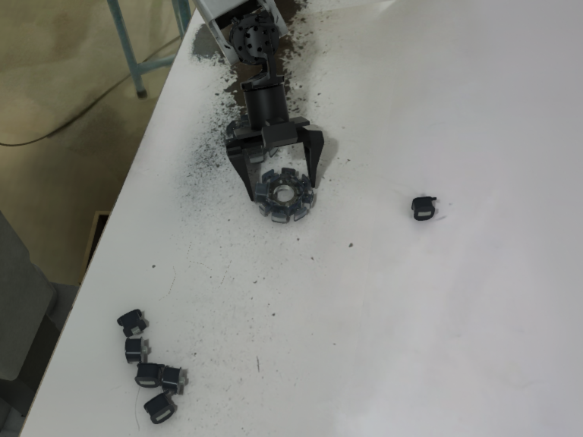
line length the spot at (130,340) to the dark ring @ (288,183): 31.6 centimetres
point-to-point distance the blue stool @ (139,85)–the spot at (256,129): 134.4 centimetres
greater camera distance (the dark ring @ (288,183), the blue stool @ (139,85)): the blue stool
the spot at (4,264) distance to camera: 95.9 centimetres
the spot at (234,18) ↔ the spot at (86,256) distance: 90.8 centimetres
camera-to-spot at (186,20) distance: 177.2 centimetres
